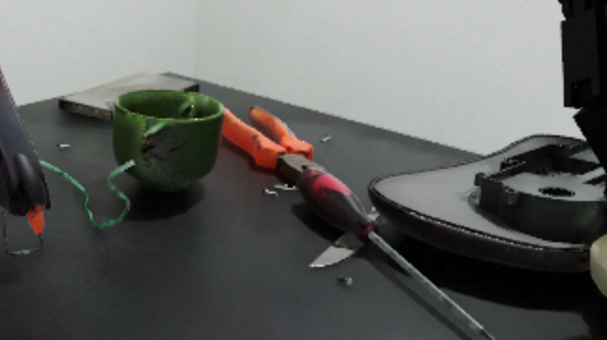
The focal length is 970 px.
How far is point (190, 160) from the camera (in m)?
0.790
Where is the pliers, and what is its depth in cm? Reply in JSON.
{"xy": [279, 156], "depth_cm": 88.2}
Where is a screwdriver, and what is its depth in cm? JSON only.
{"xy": [326, 205], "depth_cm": 76.2}
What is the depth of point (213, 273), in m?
0.680
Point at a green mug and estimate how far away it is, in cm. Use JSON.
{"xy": [149, 128], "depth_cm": 77.7}
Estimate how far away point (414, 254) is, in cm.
73.4
